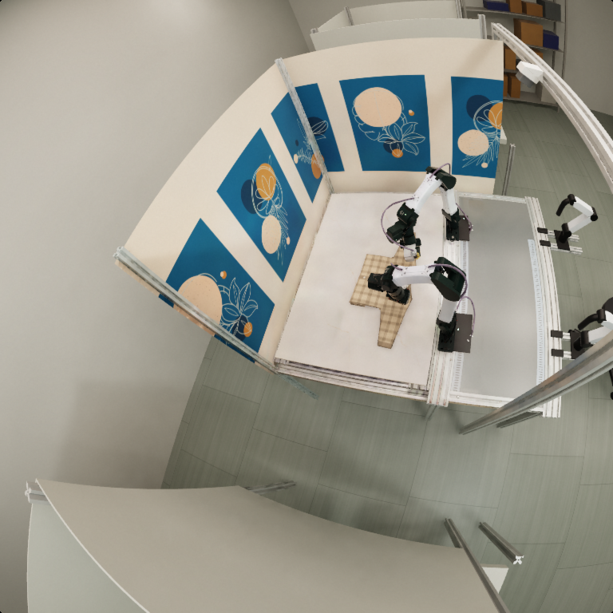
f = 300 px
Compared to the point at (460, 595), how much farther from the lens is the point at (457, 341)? 0.74 metres
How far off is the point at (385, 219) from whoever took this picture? 1.60 metres
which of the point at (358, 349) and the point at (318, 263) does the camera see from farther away The point at (318, 263)
